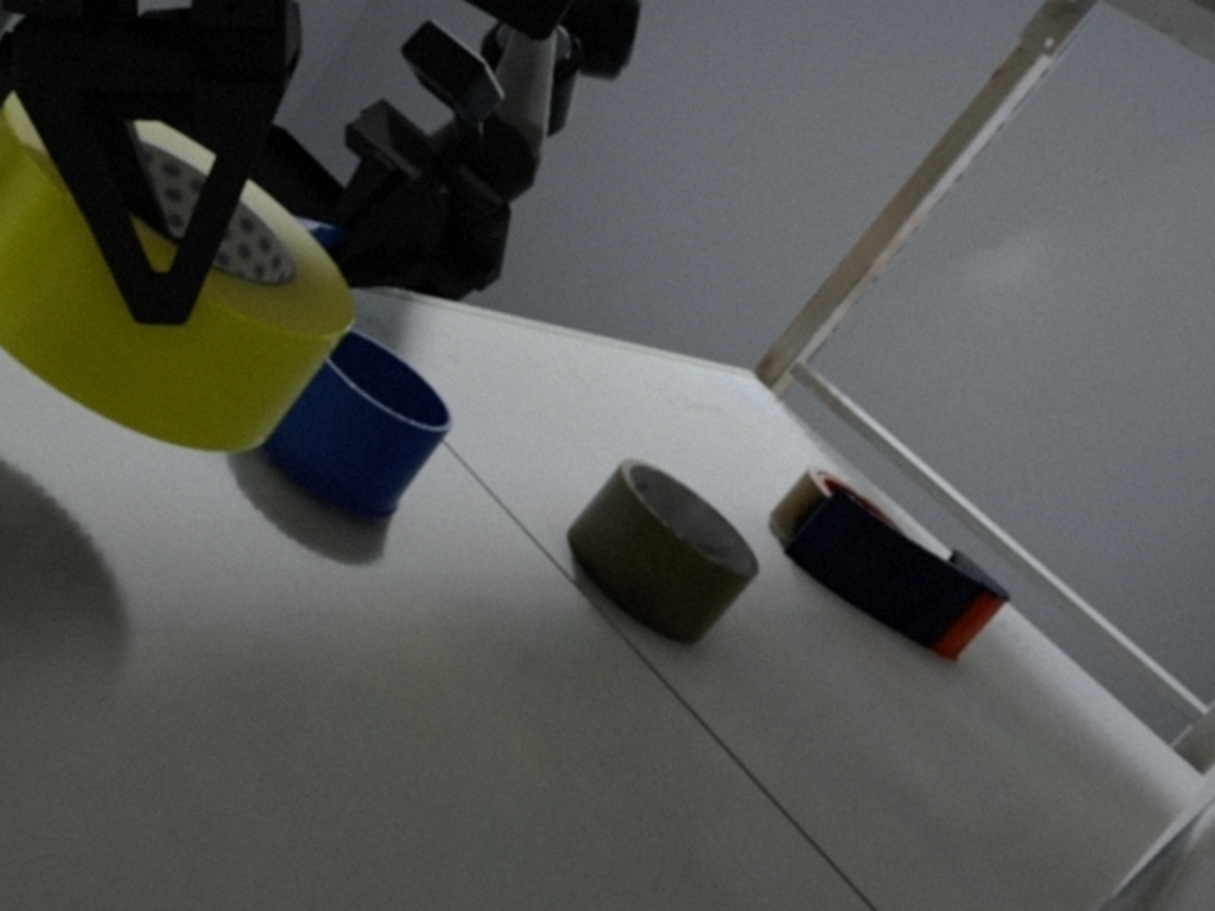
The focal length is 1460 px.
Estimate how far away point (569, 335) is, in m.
1.10
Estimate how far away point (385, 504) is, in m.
0.62
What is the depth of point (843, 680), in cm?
81.9
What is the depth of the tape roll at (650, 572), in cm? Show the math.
Physical size ≈ 8.5 cm
Edge pixels: (593, 495), (728, 608)
Apparent size = √((728 − 593)² + (608 − 495)²) = 176 px
Depth = focal length × physical size ÷ apparent size = 1460 × 8.5 ÷ 176 = 70.5 cm
